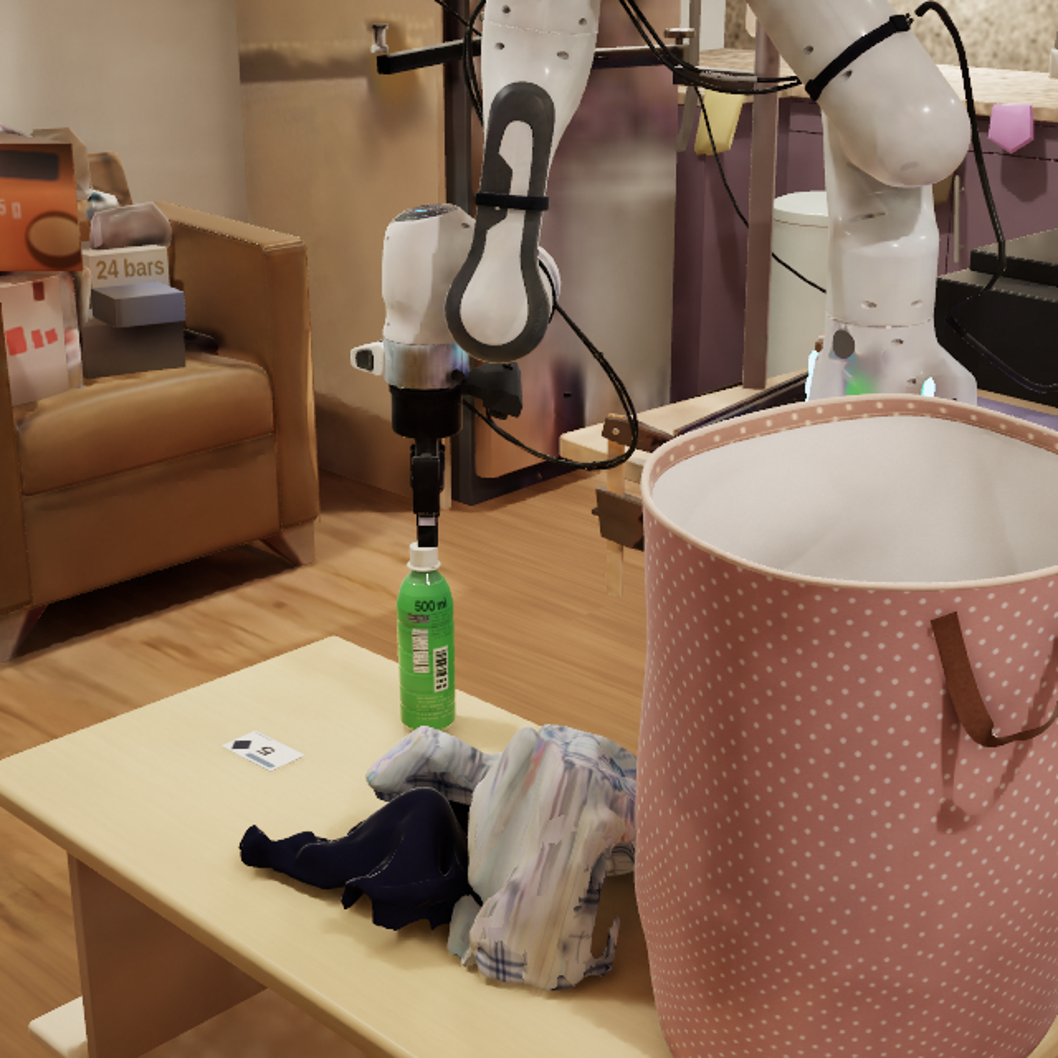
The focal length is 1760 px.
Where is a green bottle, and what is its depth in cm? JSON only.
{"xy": [428, 686], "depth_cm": 192.1}
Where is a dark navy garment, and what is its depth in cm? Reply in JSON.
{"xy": [428, 860], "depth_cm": 155.7}
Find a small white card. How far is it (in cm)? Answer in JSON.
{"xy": [266, 748], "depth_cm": 191.2}
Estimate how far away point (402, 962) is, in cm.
153.8
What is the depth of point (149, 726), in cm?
196.7
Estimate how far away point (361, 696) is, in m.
2.037
